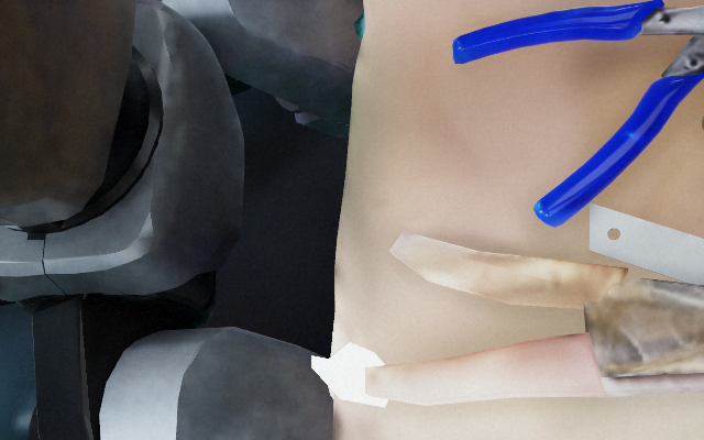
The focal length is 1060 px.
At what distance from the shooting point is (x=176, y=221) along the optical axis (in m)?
0.44

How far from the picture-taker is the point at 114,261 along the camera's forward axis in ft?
1.41

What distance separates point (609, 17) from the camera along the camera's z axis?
39.5 cm

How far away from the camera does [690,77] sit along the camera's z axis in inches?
15.03

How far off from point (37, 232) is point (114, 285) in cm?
3.8

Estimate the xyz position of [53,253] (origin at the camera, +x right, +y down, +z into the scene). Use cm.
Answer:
(-12.3, 1.4, 43.4)

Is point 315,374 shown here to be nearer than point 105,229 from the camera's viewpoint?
No

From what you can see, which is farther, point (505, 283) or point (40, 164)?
point (505, 283)

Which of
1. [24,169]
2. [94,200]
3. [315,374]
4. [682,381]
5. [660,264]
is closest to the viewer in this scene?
[24,169]

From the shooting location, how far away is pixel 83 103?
321mm

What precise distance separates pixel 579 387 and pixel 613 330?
0.076ft

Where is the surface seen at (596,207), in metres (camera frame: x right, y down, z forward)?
(0.088, -0.005, 0.381)

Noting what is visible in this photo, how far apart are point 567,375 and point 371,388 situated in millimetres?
67

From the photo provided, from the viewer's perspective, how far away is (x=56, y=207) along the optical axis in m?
0.34

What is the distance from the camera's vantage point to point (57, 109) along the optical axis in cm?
29.7

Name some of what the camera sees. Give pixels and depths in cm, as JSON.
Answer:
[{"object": "blue handled pliers", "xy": [595, 182], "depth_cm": 37.5}, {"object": "silver cutter blade", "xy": [683, 250], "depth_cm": 36.8}]

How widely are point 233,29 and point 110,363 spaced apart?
0.17m

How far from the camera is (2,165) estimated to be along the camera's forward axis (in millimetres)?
282
